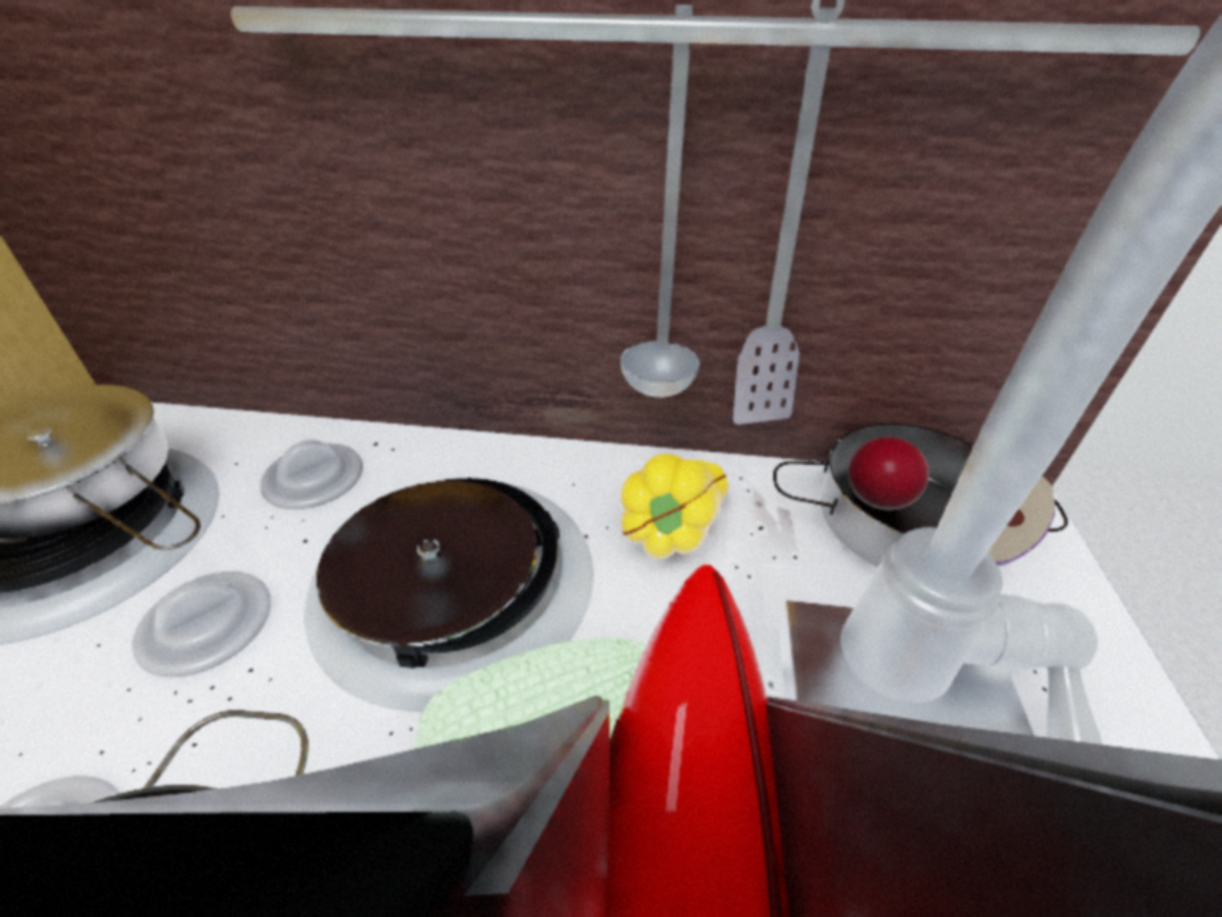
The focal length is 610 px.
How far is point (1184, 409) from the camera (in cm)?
104.6
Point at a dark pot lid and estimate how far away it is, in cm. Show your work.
Location: (441, 593)
Edge pixels: (318, 599), (532, 528)
Size in the image = √((532 − 318)² + (599 − 528)²) = 225 px
Physical size ≈ 9.2 cm
Depth = focal length × physical size ÷ size in the image = 610 × 9.2 ÷ 225 = 24.9 cm
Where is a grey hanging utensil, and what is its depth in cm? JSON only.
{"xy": [657, 358], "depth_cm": 31.8}
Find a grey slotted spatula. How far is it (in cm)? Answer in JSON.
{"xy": [775, 304], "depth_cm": 28.2}
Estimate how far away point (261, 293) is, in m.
0.331
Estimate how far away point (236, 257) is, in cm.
31.8
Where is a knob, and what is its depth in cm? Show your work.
Location: (188, 631)
Edge pixels: (181, 584), (221, 663)
Size in the image = √((221 − 181)² + (663 − 584)²) = 89 px
Physical size ≈ 3.7 cm
Depth = focal length × physical size ÷ size in the image = 610 × 3.7 ÷ 89 = 25.4 cm
